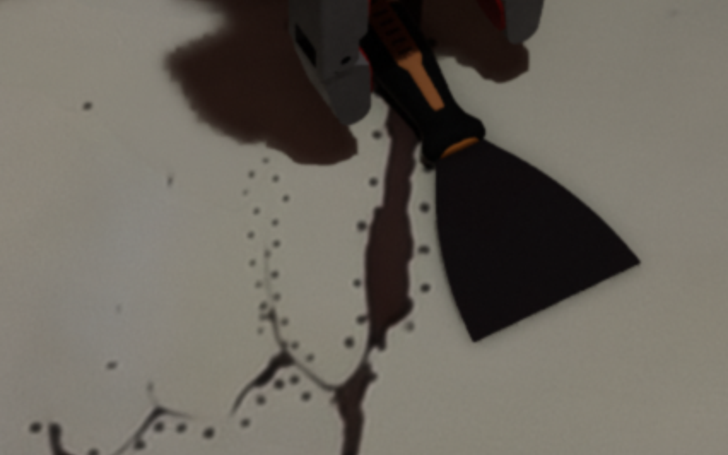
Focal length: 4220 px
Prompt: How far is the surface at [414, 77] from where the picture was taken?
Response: About 2.24m.

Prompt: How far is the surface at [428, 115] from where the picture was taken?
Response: About 2.23m.

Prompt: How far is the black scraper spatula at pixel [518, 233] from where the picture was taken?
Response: About 2.21m.

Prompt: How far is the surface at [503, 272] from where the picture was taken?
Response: About 2.19m.

